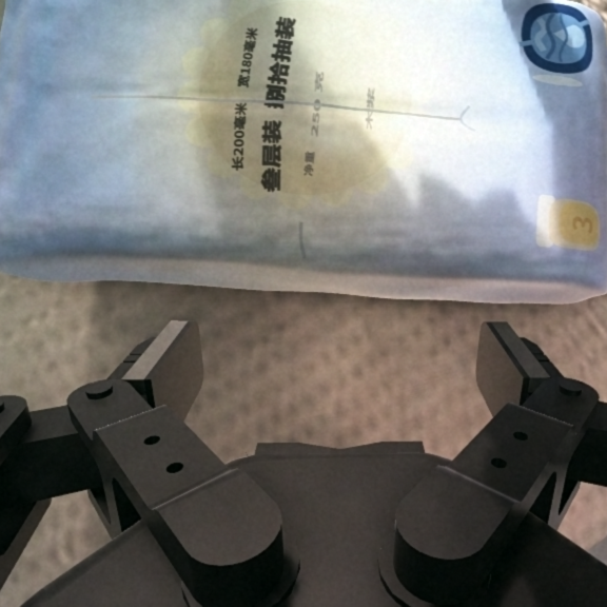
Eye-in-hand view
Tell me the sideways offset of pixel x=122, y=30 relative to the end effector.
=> Taken left-right from the claw, pixel x=122, y=30 is located 7.0 cm to the left.
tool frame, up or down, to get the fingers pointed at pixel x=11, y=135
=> For pointing at pixel x=11, y=135, the required vertical shift in the gripper's frame is up.
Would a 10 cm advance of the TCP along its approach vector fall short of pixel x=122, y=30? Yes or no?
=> no
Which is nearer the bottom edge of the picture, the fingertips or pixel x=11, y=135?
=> The fingertips are closer to the bottom edge than pixel x=11, y=135.
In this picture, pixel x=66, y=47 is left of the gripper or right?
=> In the photo, pixel x=66, y=47 is found to the left of the gripper.
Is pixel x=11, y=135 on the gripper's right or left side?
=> Pixel x=11, y=135 is positioned to the gripper's left.
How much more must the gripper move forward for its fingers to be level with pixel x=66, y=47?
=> Moving straight along its axis, the tool tip reaches the level of pixel x=66, y=47 after 4.3 cm.
